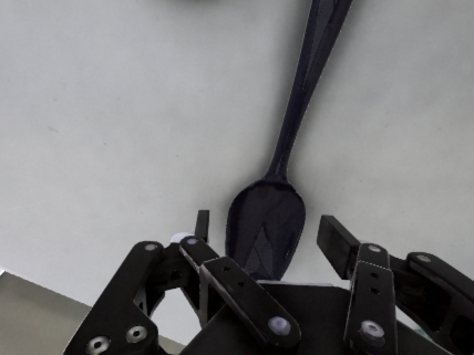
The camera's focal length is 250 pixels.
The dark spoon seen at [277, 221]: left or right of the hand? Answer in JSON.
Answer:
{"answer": "right"}
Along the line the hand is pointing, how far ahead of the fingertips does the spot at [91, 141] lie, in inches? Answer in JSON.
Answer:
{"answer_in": 0.4}
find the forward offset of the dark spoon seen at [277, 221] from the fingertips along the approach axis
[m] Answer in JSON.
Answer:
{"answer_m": 0.013}
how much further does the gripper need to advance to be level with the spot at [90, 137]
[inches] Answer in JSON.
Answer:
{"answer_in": 0.3}
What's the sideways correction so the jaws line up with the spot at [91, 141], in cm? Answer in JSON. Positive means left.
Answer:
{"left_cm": 11.4}
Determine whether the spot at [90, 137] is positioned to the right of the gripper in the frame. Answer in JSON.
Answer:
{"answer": false}
